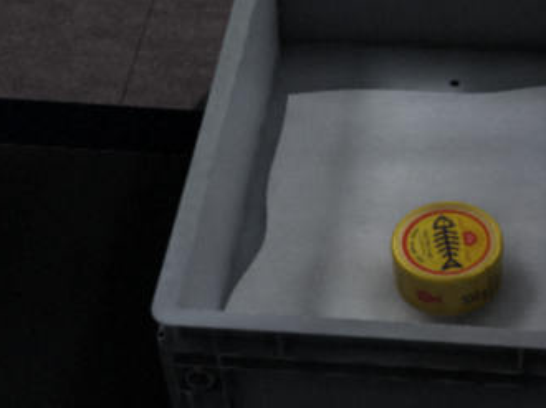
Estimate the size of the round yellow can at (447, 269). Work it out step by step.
Physical size ≈ 8.0 cm
Endpoints: (447, 201), (447, 317)
Size in pixels = 317 - 201 = 116 px
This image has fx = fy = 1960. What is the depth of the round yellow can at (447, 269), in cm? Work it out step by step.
Distance = focal length × physical size / size in pixels = 1960 × 8.0 / 116 = 135.2 cm
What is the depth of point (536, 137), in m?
1.402
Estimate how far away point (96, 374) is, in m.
1.280
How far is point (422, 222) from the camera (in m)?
1.305
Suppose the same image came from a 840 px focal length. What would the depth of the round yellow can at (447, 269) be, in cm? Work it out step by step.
Distance = focal length × physical size / size in pixels = 840 × 8.0 / 116 = 57.9 cm
